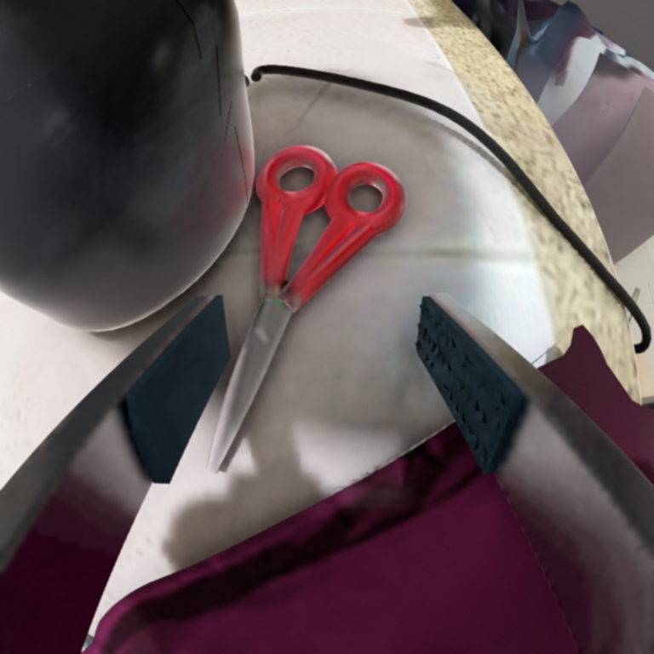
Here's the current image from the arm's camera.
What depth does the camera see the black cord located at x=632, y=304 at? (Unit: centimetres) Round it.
Estimated at 12 centimetres.
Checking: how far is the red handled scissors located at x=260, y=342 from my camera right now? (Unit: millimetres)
Maybe 109 millimetres.
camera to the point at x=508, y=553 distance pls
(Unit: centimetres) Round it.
I'd say 7 centimetres.
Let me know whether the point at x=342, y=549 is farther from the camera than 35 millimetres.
yes
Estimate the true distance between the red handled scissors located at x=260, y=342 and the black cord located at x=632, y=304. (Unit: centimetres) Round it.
~18 centimetres
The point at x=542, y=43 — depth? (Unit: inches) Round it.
14 inches or so.
